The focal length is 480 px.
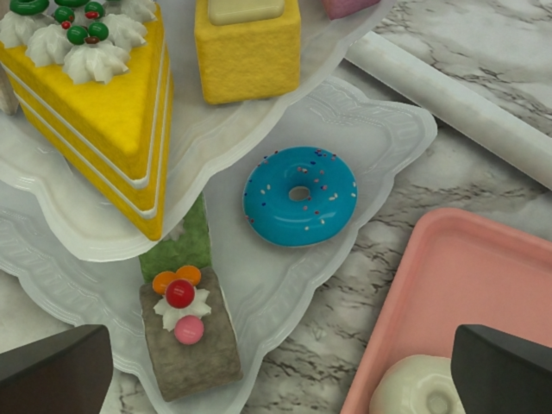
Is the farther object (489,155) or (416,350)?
(489,155)

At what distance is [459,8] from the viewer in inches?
15.59

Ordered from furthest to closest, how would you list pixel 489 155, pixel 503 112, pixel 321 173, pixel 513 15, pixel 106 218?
pixel 513 15
pixel 489 155
pixel 503 112
pixel 321 173
pixel 106 218

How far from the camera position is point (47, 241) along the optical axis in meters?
0.275

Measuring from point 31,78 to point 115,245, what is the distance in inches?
1.94

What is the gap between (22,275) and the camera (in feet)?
0.848

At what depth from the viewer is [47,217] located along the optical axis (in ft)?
0.421

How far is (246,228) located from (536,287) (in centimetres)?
16.9

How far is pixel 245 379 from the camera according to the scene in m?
0.227

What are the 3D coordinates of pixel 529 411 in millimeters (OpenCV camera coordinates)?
(32, 26, 60)

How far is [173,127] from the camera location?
0.156 metres

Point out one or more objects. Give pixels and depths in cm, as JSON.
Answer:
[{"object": "yellow cake slice", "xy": [66, 59], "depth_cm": 11.9}, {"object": "blue donut", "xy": [301, 217], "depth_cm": 25.9}, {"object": "grey brown roll cake", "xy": [201, 353], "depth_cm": 20.1}]

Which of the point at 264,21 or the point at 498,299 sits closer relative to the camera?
the point at 264,21

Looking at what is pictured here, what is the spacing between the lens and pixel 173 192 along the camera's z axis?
136 millimetres

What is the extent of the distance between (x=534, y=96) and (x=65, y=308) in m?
0.341

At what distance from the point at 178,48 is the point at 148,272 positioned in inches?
4.44

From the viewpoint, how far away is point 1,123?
0.153 m

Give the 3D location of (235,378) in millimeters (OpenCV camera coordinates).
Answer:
(-18, 76, 212)
